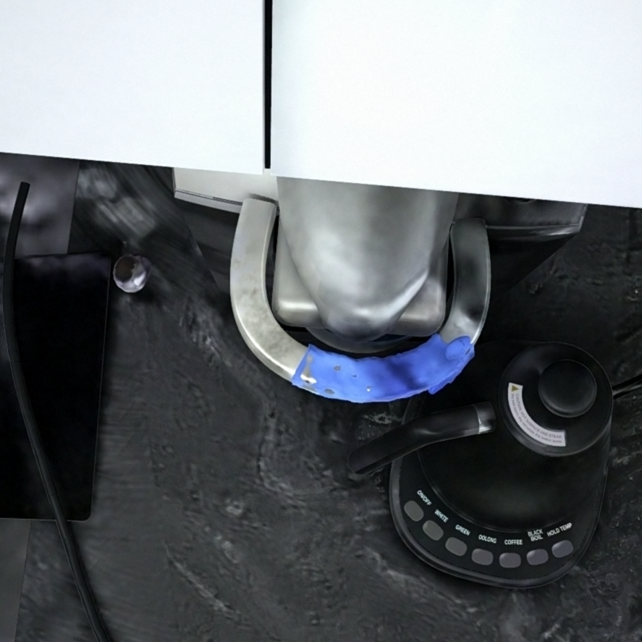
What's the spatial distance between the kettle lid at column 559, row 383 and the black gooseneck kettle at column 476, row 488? 13.9 cm
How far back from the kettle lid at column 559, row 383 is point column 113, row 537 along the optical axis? 18.6 cm, approximately.
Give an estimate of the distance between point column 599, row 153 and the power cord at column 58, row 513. It comes to 58.4 cm.
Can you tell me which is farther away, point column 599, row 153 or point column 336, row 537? Point column 336, row 537, it's more distant.
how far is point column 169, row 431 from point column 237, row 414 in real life About 5.6 cm.
